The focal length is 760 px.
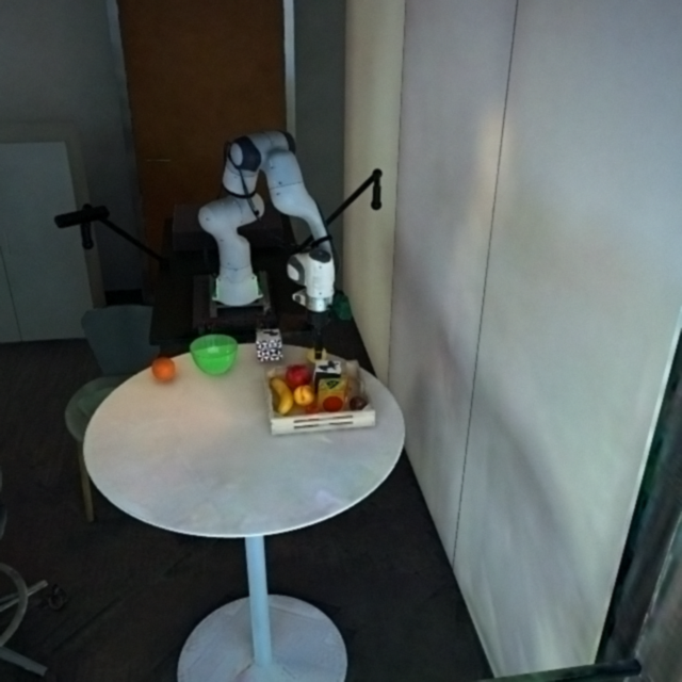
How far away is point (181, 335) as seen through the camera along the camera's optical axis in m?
2.677

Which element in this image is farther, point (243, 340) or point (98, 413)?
point (243, 340)

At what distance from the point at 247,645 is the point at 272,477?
1.108 metres

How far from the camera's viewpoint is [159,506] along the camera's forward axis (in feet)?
6.230

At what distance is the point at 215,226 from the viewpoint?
2573 mm

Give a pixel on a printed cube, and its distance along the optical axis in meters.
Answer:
(266, 339), 2.466 meters

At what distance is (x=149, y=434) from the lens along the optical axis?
2.156 metres

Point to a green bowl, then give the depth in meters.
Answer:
(213, 355), 2.497 meters

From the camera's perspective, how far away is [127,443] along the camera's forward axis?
2116 millimetres

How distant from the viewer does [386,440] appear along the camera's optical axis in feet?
7.035

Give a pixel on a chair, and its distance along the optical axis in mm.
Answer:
(18, 660), 2587 mm

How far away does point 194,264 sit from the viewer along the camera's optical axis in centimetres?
320.3

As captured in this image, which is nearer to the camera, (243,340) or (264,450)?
(264,450)

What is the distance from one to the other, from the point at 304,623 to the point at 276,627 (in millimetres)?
105

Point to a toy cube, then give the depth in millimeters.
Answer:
[328,399], 2207 millimeters

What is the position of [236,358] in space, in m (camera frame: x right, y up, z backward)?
(-0.349, -0.058, -2.518)

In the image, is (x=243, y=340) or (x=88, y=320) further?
(x=88, y=320)

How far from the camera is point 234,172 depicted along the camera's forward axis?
2.483m

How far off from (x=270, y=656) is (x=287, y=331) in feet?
3.813

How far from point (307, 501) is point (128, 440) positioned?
22.32 inches

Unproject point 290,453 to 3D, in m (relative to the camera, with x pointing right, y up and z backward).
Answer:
(-0.140, -0.310, -2.089)
